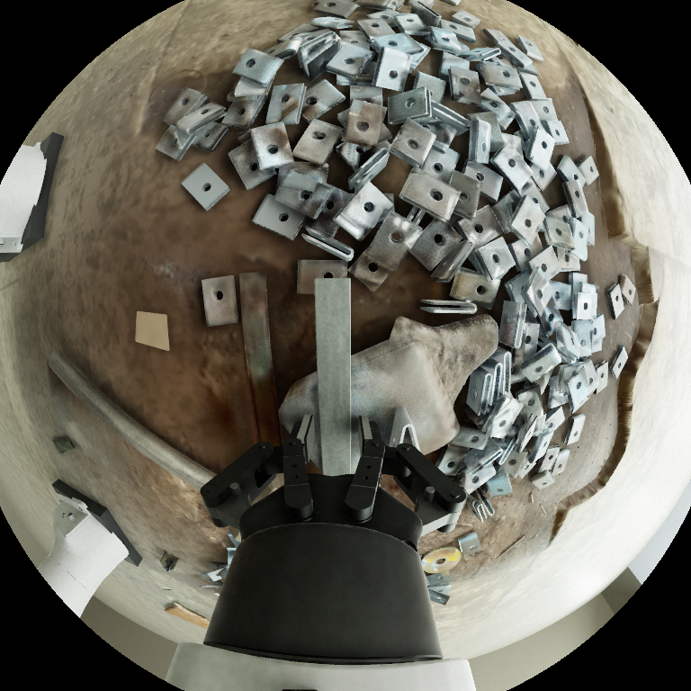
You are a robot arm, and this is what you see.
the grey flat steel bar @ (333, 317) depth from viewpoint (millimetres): 180
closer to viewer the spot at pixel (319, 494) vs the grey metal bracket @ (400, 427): spot at pixel (319, 494)
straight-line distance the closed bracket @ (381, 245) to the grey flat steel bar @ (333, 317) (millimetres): 70
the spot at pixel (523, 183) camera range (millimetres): 179
